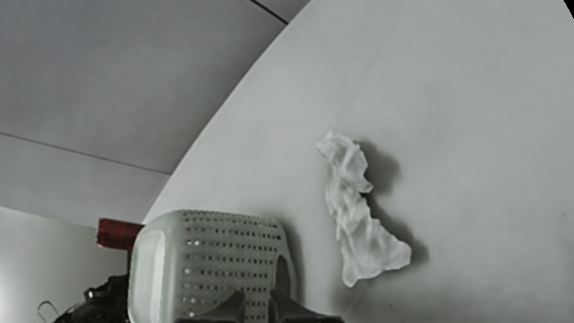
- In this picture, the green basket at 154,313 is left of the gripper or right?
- Left.
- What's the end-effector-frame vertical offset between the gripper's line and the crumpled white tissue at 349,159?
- 88 mm up.
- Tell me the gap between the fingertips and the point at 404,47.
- 215 mm.
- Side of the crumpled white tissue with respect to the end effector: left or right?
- Right.
